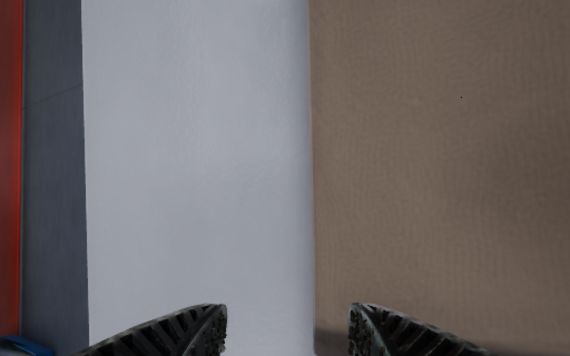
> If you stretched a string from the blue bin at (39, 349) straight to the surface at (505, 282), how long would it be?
174 centimetres
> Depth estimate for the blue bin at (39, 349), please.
147 centimetres
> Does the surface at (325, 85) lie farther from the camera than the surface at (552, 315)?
Yes
